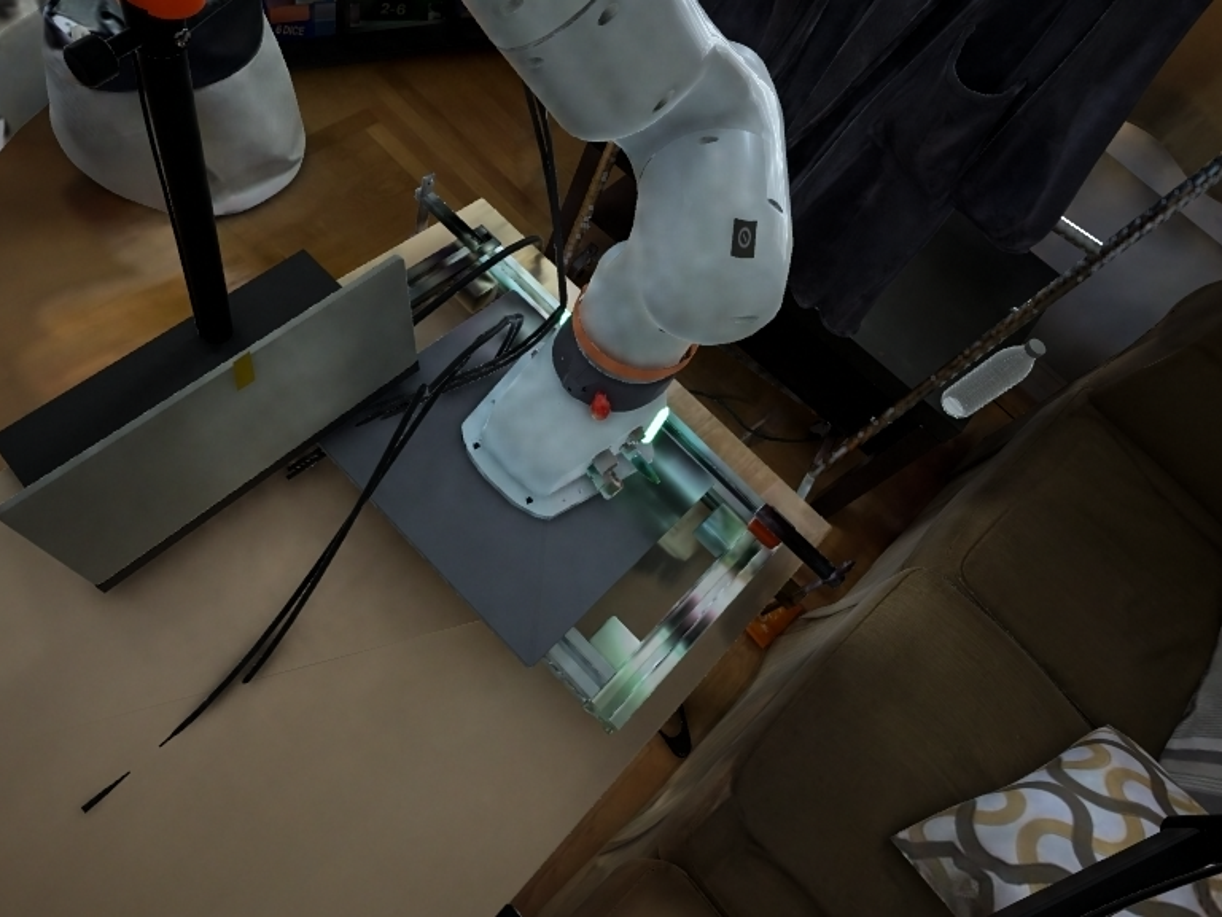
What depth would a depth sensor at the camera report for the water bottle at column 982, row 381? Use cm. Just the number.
135

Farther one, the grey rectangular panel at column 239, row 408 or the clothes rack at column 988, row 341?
clothes rack

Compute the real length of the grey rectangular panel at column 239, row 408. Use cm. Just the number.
36

